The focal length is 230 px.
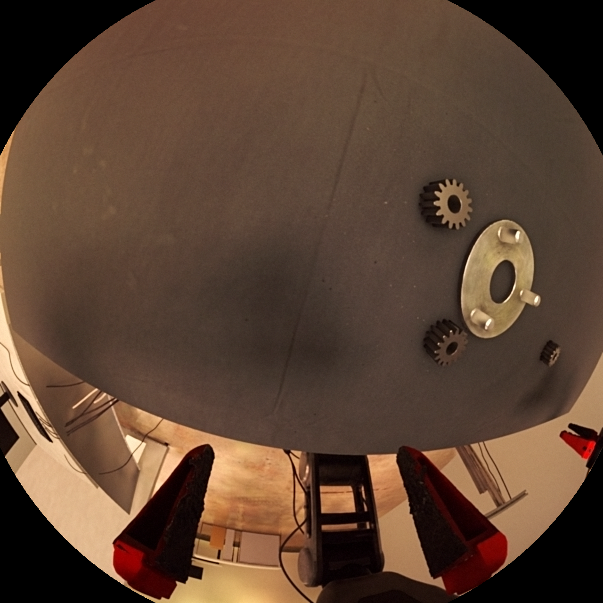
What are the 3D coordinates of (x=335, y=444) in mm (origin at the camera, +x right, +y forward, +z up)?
(45, 264, -190)

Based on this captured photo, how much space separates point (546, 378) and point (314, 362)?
0.522 metres

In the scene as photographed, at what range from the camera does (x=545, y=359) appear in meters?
0.229

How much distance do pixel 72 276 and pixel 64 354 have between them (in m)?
0.147

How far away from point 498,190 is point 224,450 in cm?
212.7

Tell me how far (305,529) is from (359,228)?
651 millimetres

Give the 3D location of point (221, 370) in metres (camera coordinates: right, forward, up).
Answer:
(-0.080, 0.216, -0.070)

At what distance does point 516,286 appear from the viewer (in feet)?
0.616

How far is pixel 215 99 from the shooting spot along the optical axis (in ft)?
0.430

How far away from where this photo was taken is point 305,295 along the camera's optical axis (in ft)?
0.631

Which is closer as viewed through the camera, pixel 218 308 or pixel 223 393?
pixel 218 308

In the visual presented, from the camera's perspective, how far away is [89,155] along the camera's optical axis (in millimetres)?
132

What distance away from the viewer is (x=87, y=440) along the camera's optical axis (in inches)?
24.42

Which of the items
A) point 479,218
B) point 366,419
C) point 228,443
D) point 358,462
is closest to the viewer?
point 479,218

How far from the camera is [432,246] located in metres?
0.180

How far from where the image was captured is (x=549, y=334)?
229 mm

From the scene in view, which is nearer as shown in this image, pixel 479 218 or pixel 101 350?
pixel 479 218
